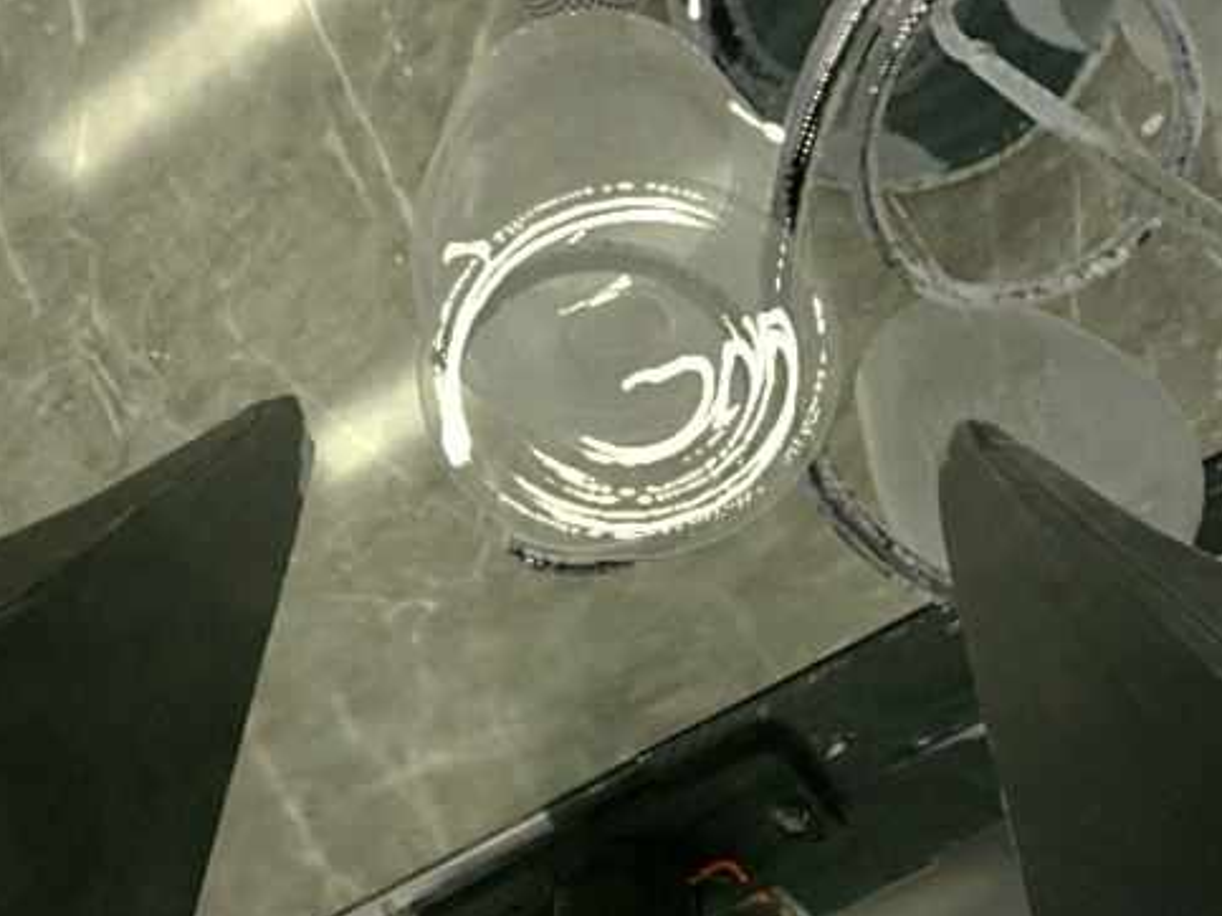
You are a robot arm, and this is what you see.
A gripper closing on the clear wine glass at (603, 398) needs an opening of about 4.8 cm.
The distance between the lens and the silver stand at (937, 46) is 33.8 cm.
